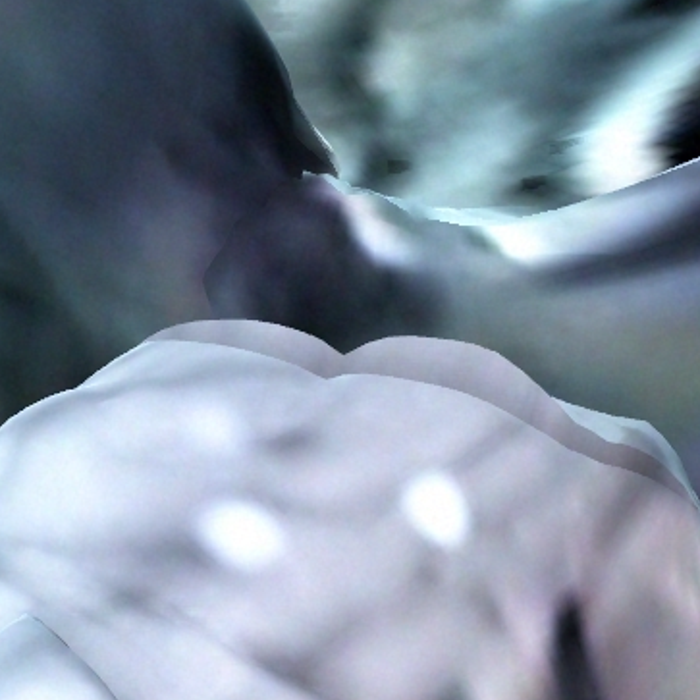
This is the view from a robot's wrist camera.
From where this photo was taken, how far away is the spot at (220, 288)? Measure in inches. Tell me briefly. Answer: In this image, the depth of the spot at (220, 288) is roughly 5.6 in.
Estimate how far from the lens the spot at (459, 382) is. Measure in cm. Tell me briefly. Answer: The distance from the camera to the spot at (459, 382) is 12.4 cm.
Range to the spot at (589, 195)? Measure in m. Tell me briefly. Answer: The spot at (589, 195) is at a depth of 0.173 m.
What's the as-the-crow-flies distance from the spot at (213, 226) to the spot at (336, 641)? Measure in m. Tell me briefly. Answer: The spot at (213, 226) and the spot at (336, 641) sit about 0.068 m from each other.
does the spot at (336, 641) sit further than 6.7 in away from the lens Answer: no
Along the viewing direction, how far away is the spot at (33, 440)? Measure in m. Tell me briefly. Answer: The range from the camera to the spot at (33, 440) is 0.104 m.
